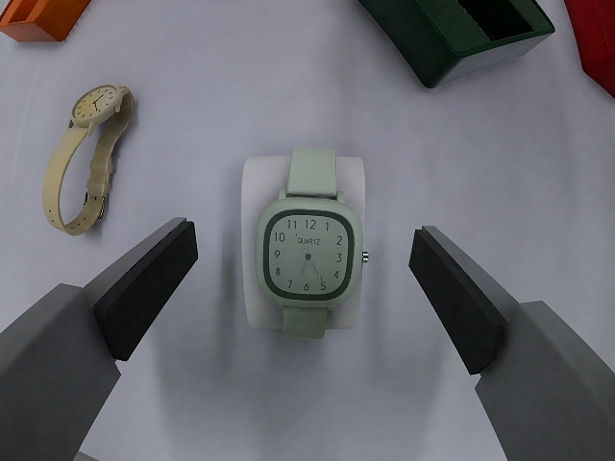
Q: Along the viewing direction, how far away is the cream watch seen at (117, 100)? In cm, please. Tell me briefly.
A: Roughly 11.5 cm.
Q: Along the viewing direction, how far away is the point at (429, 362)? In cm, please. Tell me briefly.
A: Roughly 14.2 cm.
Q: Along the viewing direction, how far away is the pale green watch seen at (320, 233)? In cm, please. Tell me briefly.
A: Roughly 8.8 cm.
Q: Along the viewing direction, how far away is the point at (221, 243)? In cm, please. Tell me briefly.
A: Roughly 14.0 cm.
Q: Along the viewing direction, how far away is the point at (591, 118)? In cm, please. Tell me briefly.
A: Roughly 14.0 cm.
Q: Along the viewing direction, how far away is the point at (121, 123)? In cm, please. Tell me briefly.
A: Roughly 13.5 cm.
